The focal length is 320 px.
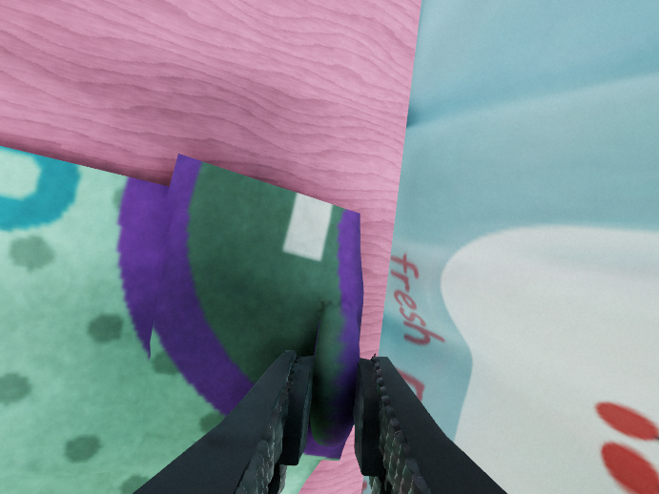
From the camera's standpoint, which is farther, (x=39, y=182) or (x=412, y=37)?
(x=412, y=37)

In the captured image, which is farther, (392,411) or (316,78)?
(316,78)

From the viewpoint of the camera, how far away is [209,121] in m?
0.109

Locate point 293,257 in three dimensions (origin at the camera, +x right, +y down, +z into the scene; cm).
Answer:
(-1.1, 0.3, 9.7)

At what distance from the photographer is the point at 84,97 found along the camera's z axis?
0.314ft

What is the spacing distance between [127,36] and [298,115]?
0.185 ft

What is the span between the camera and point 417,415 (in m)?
0.060

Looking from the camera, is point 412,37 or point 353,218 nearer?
point 353,218

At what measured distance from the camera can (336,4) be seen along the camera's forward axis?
121 mm

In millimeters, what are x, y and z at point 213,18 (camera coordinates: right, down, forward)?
(-38, -75, 106)

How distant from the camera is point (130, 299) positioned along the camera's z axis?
0.090 metres

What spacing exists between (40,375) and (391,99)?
0.150 meters

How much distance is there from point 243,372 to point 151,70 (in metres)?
0.099

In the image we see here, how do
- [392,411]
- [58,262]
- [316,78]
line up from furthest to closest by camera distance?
[316,78]
[58,262]
[392,411]

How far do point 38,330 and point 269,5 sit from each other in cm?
12.2

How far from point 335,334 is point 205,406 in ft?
0.165

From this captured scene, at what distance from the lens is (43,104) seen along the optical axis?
0.092m

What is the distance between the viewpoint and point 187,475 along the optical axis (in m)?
0.044

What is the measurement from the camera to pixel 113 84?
0.098 m

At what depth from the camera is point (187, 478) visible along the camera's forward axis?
4.3 cm

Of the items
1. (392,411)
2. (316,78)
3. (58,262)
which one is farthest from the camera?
(316,78)

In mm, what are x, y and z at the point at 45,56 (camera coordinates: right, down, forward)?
(-79, -53, 91)

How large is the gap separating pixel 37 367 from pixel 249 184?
0.240 feet
